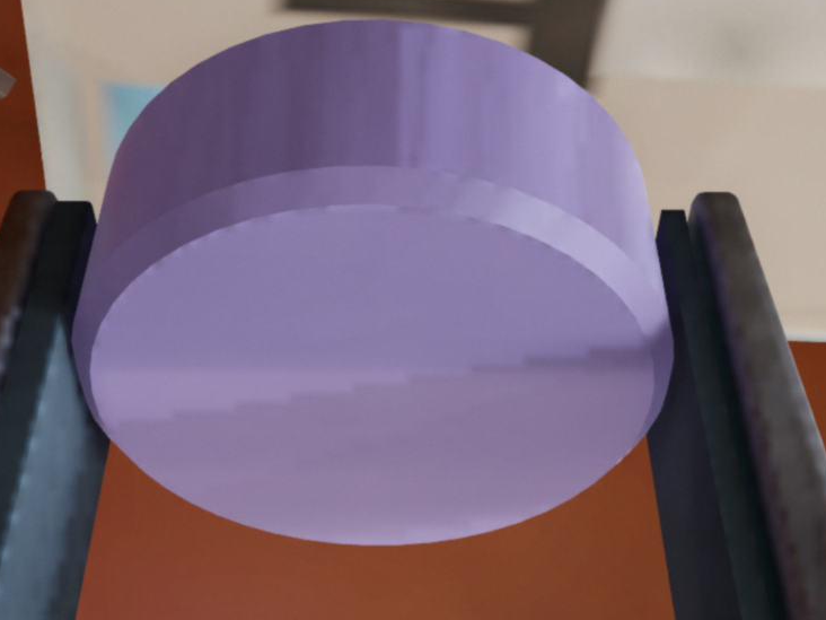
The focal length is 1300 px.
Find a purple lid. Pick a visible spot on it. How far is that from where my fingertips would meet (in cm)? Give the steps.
Where the fingertips would meet: pixel (376, 280), depth ≈ 12.0 cm
Purple lid: pixel (479, 316), depth ≈ 10.0 cm
Forward = object depth - fingertip depth = 10.0 - 12.0 = -2.0 cm
Right of the fingertips ≈ 0.8 cm
Down from the fingertips ≈ 0.1 cm
Total distance = √(forward² + right² + down²) = √((-2.0)² + 0.8² + 0.1²) = 2.2 cm
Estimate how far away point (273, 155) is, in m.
0.09
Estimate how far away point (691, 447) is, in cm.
10.1
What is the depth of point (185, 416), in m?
0.11
